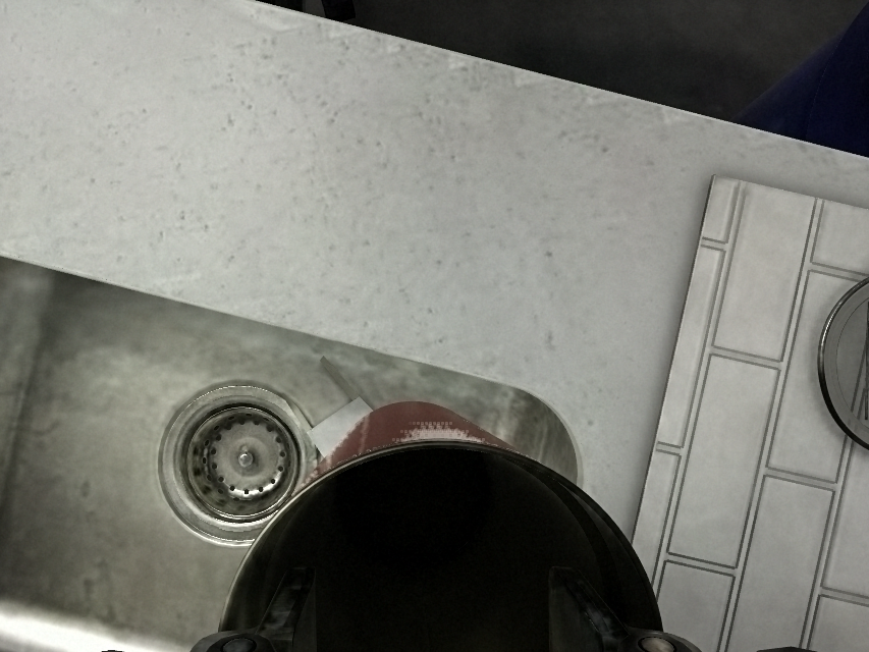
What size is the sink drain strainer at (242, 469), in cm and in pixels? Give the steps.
Actual size ≈ 8.2 cm
Opposite edges: (242, 405), (242, 517)
Size in the image = 517 - 405 = 112 px
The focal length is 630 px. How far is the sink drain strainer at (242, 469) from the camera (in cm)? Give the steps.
Depth = focal length * actual size / size in the image = 630 * 8.2 / 112 = 46.1 cm
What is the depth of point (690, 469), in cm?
29.7
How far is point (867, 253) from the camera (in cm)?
29.9
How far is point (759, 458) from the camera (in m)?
0.30
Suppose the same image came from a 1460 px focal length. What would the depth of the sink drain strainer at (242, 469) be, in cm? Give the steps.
Depth = focal length * actual size / size in the image = 1460 * 8.2 / 112 = 106.9 cm
